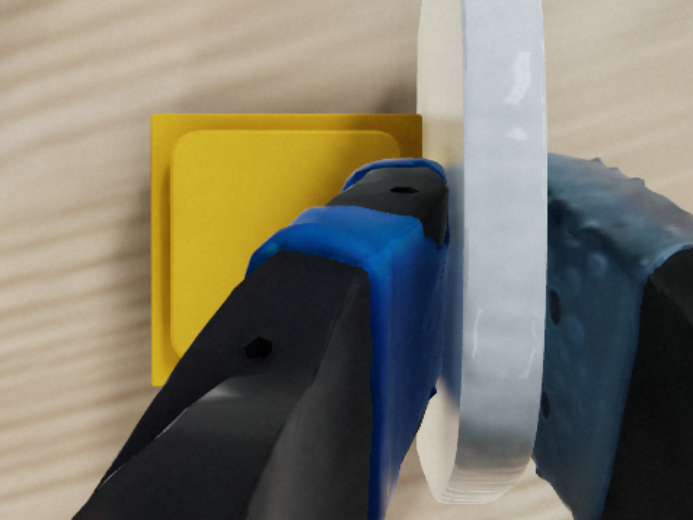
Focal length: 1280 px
Estimate depth: the point at x=552, y=44.
Approx. 17.8 cm
Verify: the point at x=358, y=377 has smaller depth from the camera than the point at x=348, y=104. Yes or no?
Yes
Is the point at x=443, y=453 at a shallower depth than the point at x=243, y=35? Yes or no?
Yes
From where this photo was taken, how far away is the point at x=409, y=503?
Approx. 17.5 cm
Quick check: how far is the point at x=358, y=377 from the point at x=243, y=35?
Approx. 9.2 cm
How much is the distance from the point at x=577, y=504 to the point at x=443, y=453?
Approx. 1.2 cm
So how far is the point at x=552, y=44 from the point at x=409, y=503?
Approx. 6.6 cm
